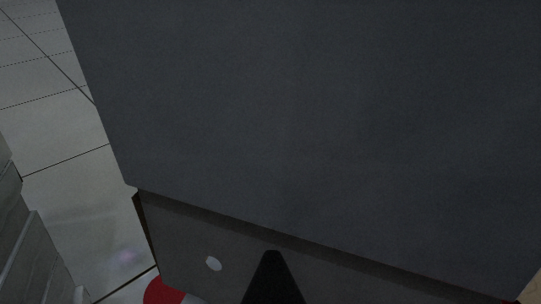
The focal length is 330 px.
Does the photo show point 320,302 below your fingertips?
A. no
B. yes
B. yes
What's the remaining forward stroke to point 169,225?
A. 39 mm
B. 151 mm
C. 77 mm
A. 39 mm
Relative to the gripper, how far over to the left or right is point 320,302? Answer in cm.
right: 2.0 cm
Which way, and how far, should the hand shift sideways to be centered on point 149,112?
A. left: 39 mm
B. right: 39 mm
A. left: 39 mm
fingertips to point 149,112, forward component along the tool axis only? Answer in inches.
0.8 in
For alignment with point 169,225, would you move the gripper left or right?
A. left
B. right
A. left
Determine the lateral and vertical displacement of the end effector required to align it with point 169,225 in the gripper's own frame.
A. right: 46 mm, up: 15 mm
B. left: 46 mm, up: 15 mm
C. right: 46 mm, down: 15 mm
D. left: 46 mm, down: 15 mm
D. left: 46 mm, down: 15 mm
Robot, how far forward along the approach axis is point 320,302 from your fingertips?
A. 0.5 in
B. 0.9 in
A. 0.5 in
